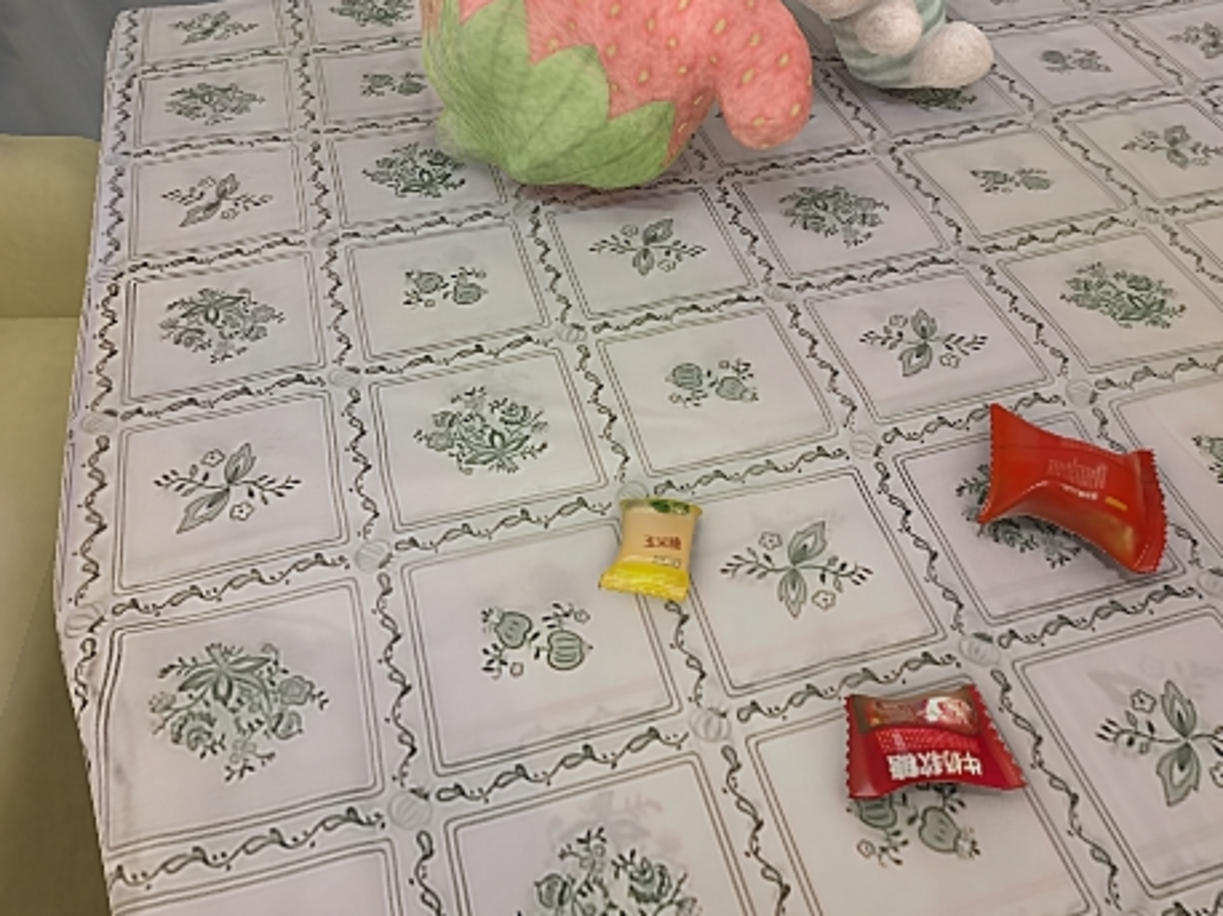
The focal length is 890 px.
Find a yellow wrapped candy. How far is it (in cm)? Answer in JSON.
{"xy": [642, 554], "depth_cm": 32.7}
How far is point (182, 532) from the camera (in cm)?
33.2
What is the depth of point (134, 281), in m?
0.414
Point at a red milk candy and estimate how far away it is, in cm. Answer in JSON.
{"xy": [893, 751], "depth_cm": 27.9}
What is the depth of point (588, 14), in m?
0.401
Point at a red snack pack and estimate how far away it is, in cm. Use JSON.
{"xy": [1026, 474], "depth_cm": 32.9}
